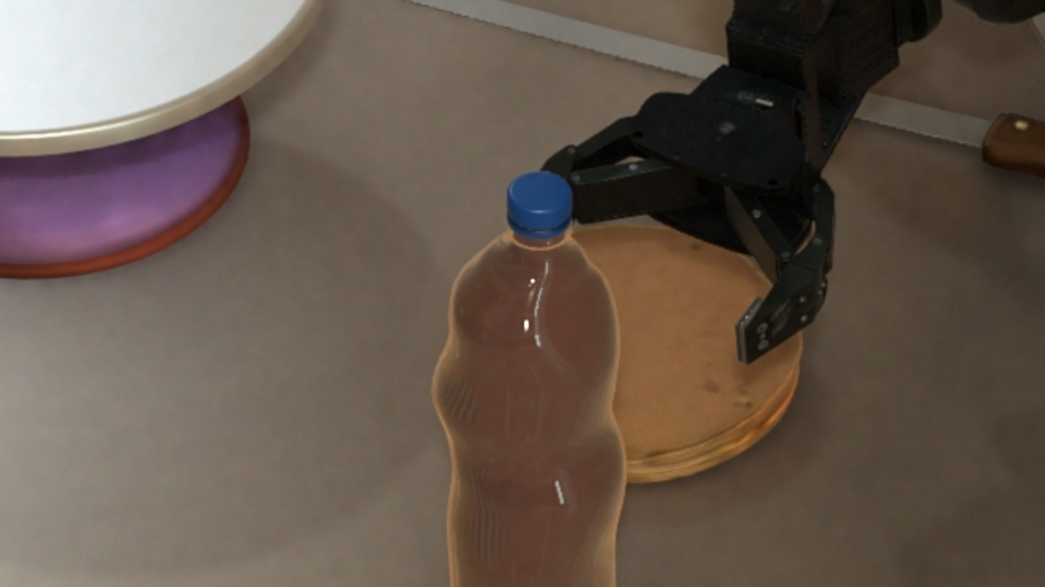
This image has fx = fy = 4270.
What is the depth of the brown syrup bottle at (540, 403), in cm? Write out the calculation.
Physical size ≈ 7.7 cm
Endpoints: (435, 409), (612, 400)
Apparent size = √((612 - 435)² + (409 - 400)²) = 177 px
Distance from the camera = focal length × physical size / apparent size = 4270 × 7.7 / 177 = 185.8 cm
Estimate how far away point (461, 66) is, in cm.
232.3
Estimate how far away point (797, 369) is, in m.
2.111
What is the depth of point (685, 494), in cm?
206.4
